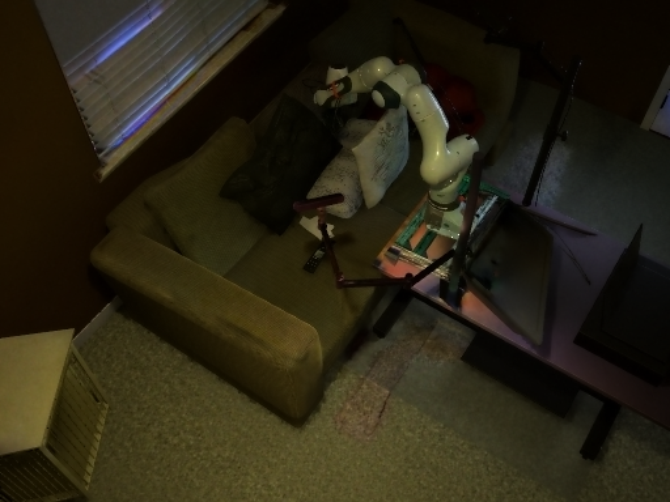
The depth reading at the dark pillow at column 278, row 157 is 3.0 m.
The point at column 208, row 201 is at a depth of 3.0 m.
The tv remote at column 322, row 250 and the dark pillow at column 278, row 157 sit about 0.5 m from each other.
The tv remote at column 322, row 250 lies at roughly 3.3 m from the camera.
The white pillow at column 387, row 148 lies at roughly 3.2 m from the camera.
